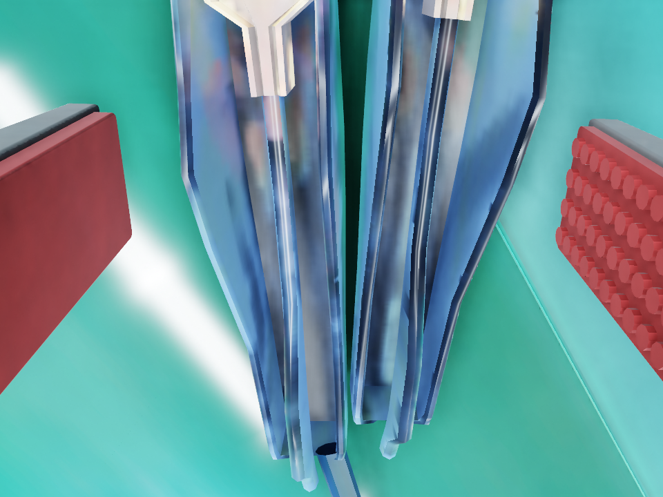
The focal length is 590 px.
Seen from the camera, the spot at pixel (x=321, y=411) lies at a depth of 5.6 inches.
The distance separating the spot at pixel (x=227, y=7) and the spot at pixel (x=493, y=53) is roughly 1.8 inches.
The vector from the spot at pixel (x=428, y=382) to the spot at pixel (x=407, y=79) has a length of 2.5 inches.
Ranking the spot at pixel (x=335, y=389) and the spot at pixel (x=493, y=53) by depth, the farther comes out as the spot at pixel (x=335, y=389).
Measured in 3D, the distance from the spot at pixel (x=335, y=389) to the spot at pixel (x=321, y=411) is 0.8 inches.
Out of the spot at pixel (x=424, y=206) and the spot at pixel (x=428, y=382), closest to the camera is the spot at pixel (x=424, y=206).
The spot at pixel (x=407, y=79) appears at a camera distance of 4.2 inches.
